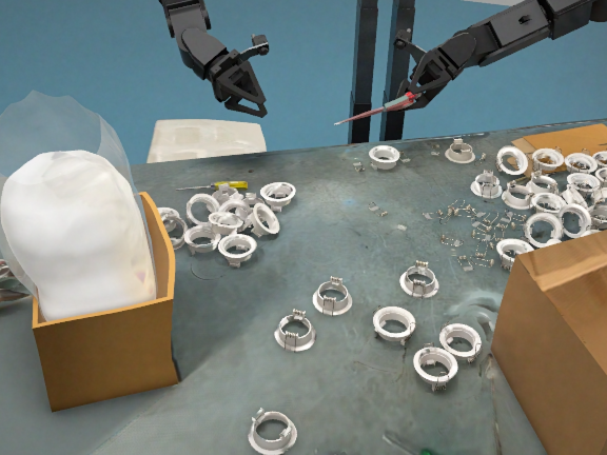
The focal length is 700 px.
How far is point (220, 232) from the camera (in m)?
1.173
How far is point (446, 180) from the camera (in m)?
1.371
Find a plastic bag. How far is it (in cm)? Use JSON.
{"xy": [57, 156], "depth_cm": 90.3}
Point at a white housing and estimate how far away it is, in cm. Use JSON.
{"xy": [430, 289], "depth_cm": 110.8}
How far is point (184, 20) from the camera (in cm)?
128.0
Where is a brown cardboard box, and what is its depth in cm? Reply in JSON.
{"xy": [138, 336], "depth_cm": 87.8}
